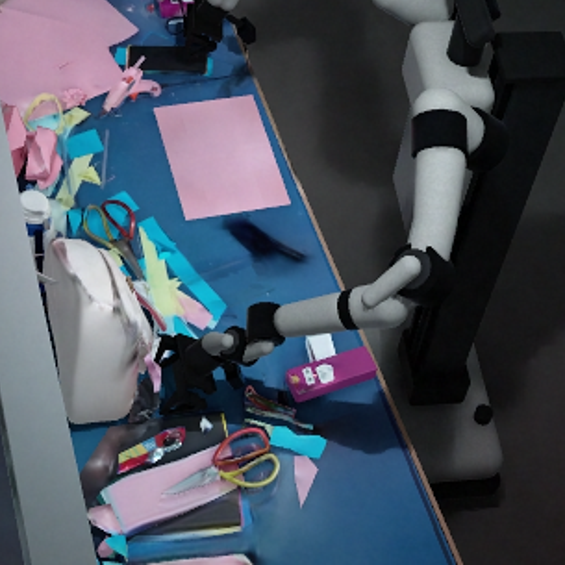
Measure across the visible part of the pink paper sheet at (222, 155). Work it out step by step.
Physical size ≈ 20.8 cm
Endpoints: (172, 170), (268, 142)
Size in pixels = √((268 - 172)² + (170 - 142)²) = 100 px
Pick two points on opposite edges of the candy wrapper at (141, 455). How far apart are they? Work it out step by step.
Physical size ≈ 12.9 cm
Endpoints: (117, 469), (185, 432)
Size in pixels = √((185 - 117)² + (469 - 432)²) = 77 px
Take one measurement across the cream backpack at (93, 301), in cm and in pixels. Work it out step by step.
Physical size ≈ 31.0 cm
Endpoints: (81, 239), (118, 418)
Size in pixels = √((118 - 81)² + (418 - 239)²) = 183 px
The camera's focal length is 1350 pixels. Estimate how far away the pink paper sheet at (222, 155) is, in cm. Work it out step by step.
Depth = focal length · physical size / size in pixels = 1350 · 20.8 / 100 = 280.8 cm
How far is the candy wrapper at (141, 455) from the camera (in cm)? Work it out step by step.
Depth = focal length · physical size / size in pixels = 1350 · 12.9 / 77 = 226.2 cm
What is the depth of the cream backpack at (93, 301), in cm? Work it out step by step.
Depth = focal length · physical size / size in pixels = 1350 · 31.0 / 183 = 228.7 cm
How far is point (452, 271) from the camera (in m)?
2.05
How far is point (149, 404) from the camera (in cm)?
230.1
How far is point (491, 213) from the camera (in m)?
2.54
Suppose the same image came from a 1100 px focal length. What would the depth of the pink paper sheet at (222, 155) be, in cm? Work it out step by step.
Depth = focal length · physical size / size in pixels = 1100 · 20.8 / 100 = 228.8 cm
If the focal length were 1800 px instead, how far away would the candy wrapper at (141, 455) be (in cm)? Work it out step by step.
Depth = focal length · physical size / size in pixels = 1800 · 12.9 / 77 = 301.6 cm
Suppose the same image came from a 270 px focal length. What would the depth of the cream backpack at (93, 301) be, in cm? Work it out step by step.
Depth = focal length · physical size / size in pixels = 270 · 31.0 / 183 = 45.7 cm
